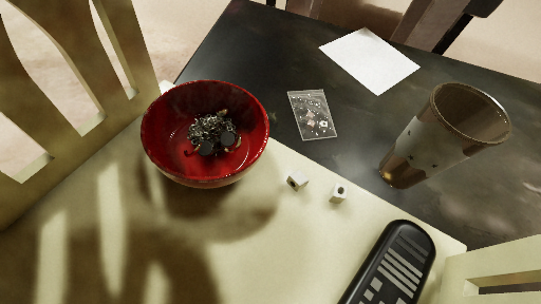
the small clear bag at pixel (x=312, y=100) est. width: 6.4 centimeters
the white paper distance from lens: 59.4 centimeters
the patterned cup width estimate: 8.5 centimeters
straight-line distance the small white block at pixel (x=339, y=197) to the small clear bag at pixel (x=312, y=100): 24.3 centimeters
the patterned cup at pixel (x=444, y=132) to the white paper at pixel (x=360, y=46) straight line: 38.1 centimeters
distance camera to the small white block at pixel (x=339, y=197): 26.7 centimeters
